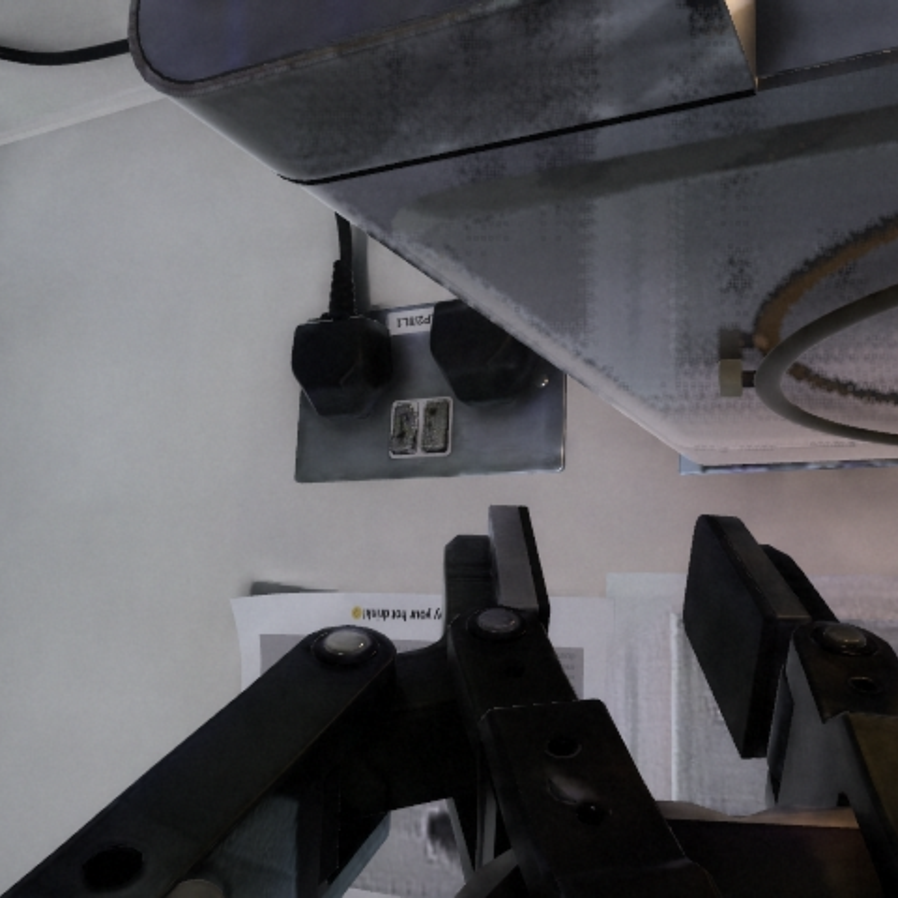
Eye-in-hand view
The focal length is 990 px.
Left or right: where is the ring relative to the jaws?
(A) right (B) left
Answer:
A
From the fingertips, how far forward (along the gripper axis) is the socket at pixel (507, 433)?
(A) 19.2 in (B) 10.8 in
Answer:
B
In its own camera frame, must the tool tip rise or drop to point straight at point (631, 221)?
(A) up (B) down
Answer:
A
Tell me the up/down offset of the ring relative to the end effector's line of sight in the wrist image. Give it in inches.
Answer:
up: 0.5 in
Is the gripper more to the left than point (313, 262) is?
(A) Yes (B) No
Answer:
B
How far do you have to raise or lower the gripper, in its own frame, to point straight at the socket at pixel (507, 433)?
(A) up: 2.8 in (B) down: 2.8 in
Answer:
B
